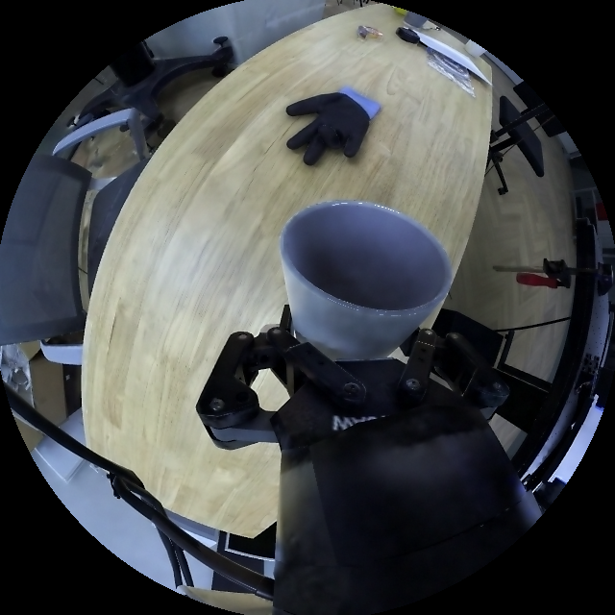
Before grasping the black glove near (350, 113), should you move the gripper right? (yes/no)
yes
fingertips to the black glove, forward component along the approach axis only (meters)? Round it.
0.17
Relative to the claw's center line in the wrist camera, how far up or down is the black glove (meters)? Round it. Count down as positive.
-0.24
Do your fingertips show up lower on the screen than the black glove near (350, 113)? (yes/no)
yes
